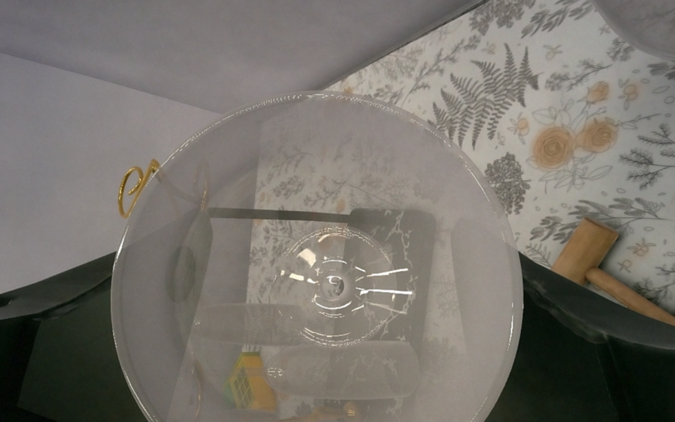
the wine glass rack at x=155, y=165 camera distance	42 cm
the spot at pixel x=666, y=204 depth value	36 cm
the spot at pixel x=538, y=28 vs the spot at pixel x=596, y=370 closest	the spot at pixel x=596, y=370
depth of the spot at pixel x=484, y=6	54 cm
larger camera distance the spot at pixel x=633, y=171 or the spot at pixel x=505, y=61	the spot at pixel x=505, y=61
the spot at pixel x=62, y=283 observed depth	9 cm
